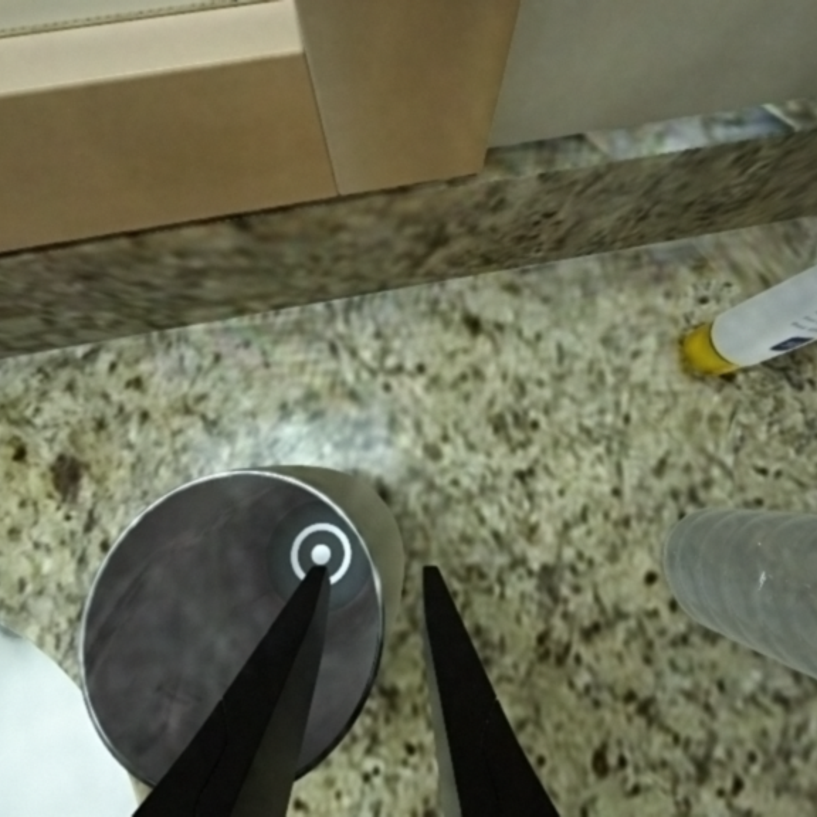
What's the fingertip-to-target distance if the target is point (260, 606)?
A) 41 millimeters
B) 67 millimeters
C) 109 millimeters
C
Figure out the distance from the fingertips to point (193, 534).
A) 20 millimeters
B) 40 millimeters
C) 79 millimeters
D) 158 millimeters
C
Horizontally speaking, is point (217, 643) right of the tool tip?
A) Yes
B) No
B
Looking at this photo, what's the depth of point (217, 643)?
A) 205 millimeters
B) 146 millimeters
B
